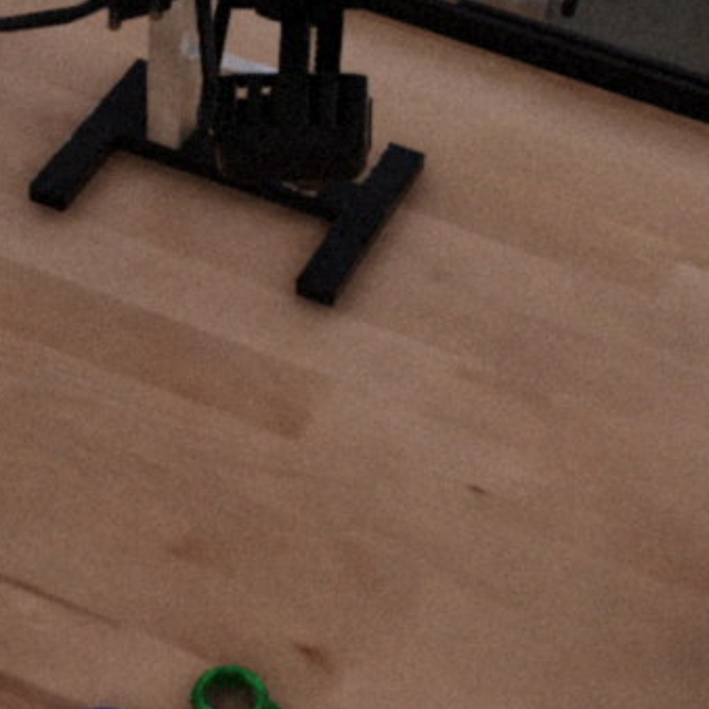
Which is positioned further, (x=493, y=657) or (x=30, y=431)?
(x=30, y=431)

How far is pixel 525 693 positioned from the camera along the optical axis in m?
0.916

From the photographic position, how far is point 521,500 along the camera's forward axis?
99.9 cm

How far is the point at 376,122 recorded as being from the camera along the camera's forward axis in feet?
3.937

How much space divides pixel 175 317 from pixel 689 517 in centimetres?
28.4

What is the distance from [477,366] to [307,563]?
16.3 centimetres

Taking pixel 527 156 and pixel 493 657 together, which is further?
pixel 527 156

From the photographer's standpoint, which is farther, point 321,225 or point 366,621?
point 321,225

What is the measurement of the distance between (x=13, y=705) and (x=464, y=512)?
240 millimetres

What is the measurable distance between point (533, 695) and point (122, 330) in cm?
29.8

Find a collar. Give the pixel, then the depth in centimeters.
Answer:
[204, 684], 88.9 centimeters

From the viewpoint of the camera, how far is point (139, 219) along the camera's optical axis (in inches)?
44.25

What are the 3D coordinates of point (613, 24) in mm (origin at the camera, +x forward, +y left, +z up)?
(2724, -340, 433)

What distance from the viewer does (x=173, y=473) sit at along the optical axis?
0.994m

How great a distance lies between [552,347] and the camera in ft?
3.536

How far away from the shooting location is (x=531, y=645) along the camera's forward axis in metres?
0.936

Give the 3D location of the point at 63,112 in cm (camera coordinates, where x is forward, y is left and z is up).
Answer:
(118.4, 16.7, 13.9)

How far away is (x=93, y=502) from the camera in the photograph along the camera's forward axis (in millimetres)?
976
